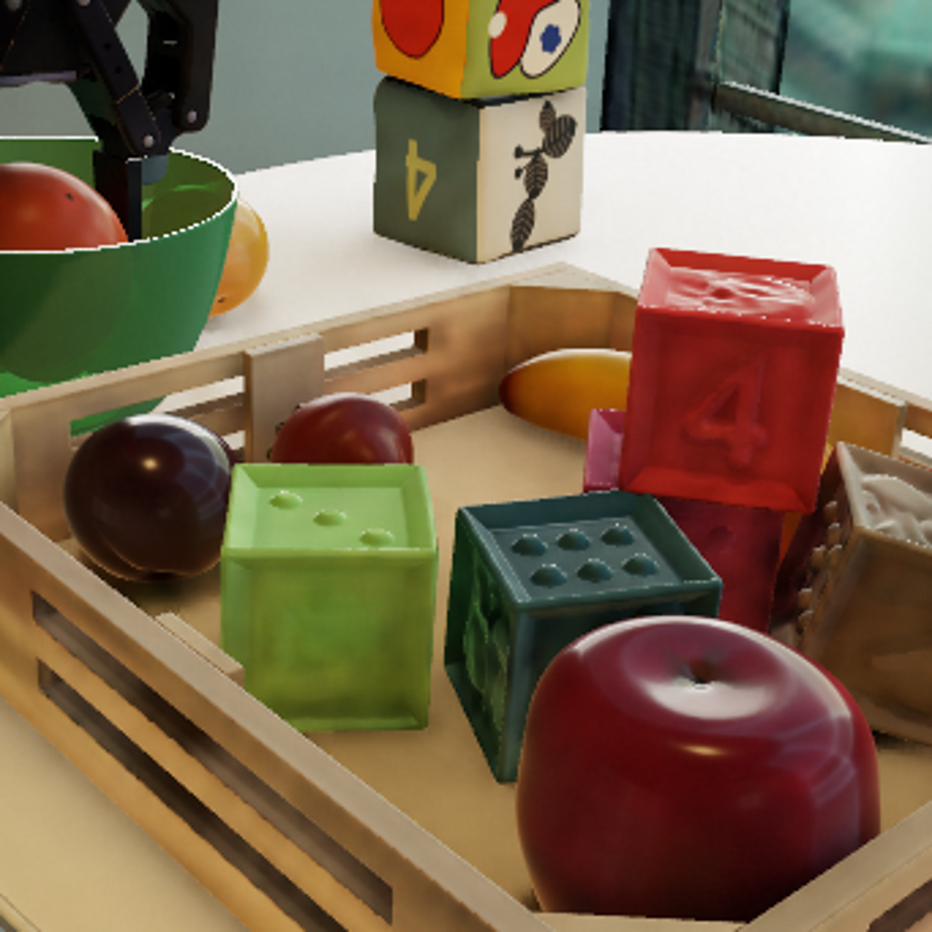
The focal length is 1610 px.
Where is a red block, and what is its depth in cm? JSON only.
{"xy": [690, 385], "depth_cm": 42.7}
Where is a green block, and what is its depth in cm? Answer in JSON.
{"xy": [314, 554], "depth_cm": 39.6}
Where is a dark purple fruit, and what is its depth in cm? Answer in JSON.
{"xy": [126, 489], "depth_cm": 46.0}
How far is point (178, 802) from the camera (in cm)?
37.8
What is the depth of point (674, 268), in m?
0.456
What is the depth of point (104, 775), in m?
0.399
